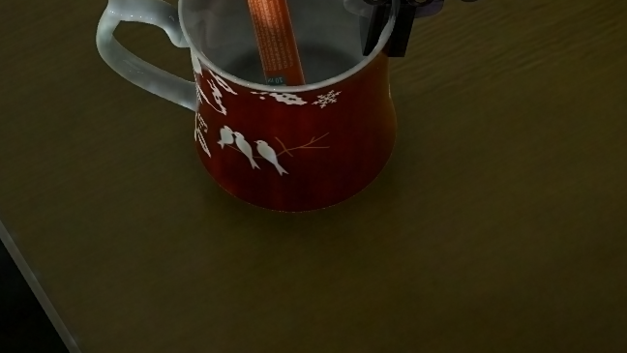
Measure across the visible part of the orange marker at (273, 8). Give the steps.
Physical size ≈ 1.6 cm
Edge pixels: (250, 14), (287, 5)
Size in the image = √((287 - 250)² + (14 - 5)²) = 38 px
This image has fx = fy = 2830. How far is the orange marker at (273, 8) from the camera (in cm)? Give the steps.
Depth = focal length · physical size / size in the image = 2830 · 1.6 / 38 = 119.2 cm
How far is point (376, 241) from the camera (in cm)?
127.4
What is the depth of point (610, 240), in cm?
126.6
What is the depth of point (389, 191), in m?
1.29
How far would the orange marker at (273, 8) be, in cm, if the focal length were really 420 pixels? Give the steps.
Depth = focal length · physical size / size in the image = 420 · 1.6 / 38 = 17.7 cm
